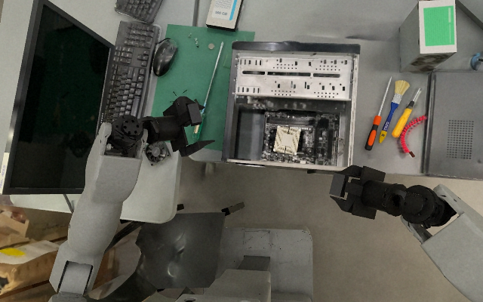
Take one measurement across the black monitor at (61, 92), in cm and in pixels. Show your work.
True size ≈ 47.5 cm
Edge pixels: (42, 193), (76, 19)
Apparent size = √((76 - 42)² + (193 - 19)²) = 177 px
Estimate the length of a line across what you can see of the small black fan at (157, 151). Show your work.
True size ≈ 8.0 cm
Edge pixels: (146, 157), (167, 147)
Apparent size = √((167 - 146)² + (157 - 147)²) = 23 px
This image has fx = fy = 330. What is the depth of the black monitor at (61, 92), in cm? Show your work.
Depth = focal length × true size / apparent size = 330 × 47.5 / 177 = 88.6 cm
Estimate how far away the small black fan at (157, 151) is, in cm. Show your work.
Depth = focal length × true size / apparent size = 330 × 8.0 / 23 = 114.8 cm
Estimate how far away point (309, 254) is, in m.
1.454
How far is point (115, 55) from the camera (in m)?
1.106
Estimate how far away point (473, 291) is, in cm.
48.5
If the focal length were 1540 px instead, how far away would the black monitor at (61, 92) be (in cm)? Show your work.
Depth = focal length × true size / apparent size = 1540 × 47.5 / 177 = 413.3 cm
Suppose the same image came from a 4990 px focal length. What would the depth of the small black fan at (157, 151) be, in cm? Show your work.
Depth = focal length × true size / apparent size = 4990 × 8.0 / 23 = 1735.7 cm
